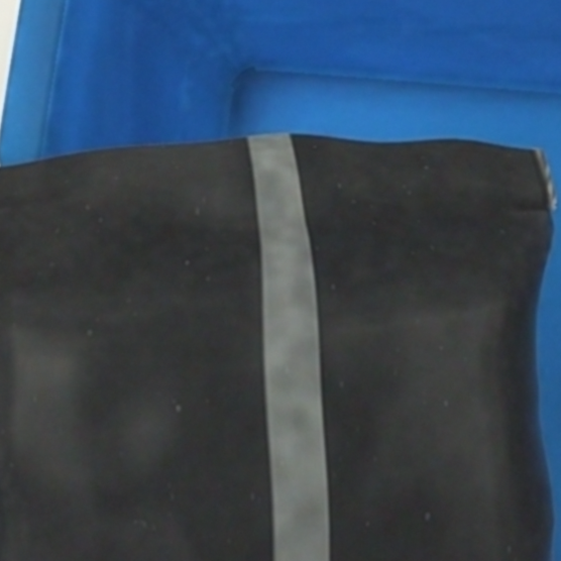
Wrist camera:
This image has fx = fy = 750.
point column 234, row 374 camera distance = 3.4 inches
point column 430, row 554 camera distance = 3.3 inches
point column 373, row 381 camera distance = 3.4 inches
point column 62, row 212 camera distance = 4.0 inches
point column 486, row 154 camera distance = 4.2 inches
